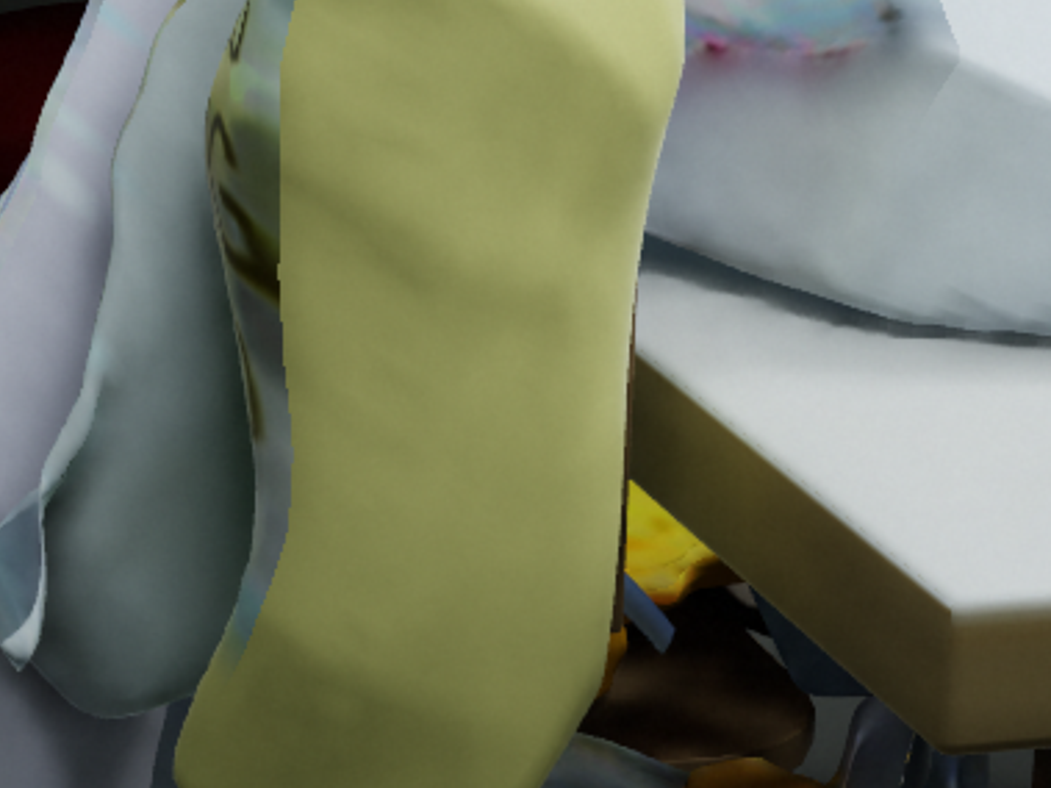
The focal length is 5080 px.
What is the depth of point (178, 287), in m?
1.397
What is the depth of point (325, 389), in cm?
133.2
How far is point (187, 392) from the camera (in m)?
1.398
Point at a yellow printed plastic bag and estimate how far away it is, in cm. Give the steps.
Location: (447, 267)
Edges: (241, 361), (626, 411)
Span in the image = √((626 − 241)² + (411 − 361)²) = 388 px
True span ≈ 10.4 cm
Depth = focal length × true span ÷ span in the image = 5080 × 10.4 ÷ 388 = 136.2 cm
